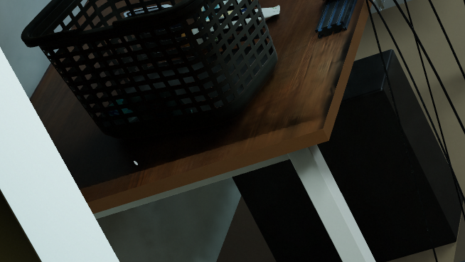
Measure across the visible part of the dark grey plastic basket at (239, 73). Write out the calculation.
Physical size ≈ 41.8 cm
Opposite edges: (54, 66), (264, 19)
Size in the image = √((264 − 54)² + (66 − 19)²) = 215 px
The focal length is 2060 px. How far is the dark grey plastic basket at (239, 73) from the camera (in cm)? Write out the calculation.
Depth = focal length × physical size / size in the image = 2060 × 41.8 / 215 = 400.5 cm
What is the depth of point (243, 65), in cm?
386.4
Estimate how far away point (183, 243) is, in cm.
493.1
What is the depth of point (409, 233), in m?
4.64
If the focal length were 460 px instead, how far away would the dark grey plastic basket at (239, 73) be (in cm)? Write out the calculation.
Depth = focal length × physical size / size in the image = 460 × 41.8 / 215 = 89.4 cm
